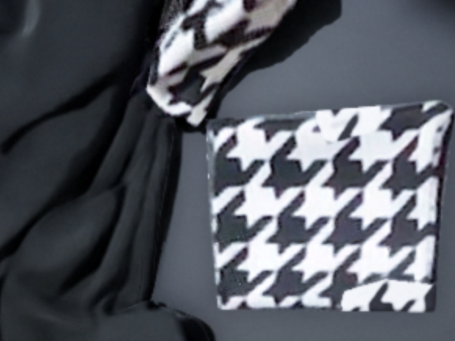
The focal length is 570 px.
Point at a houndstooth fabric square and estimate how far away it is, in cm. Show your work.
Location: (277, 232)
Opposite edges: (209, 206), (442, 206)
Size in the image = 442 - 209 = 233 px
Real size ≈ 8.8 cm
Distance = focal length * real size / size in the image = 570 * 8.8 / 233 = 21.5 cm
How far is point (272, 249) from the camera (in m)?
0.225
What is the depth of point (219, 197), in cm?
22.3
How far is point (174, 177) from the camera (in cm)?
22.7
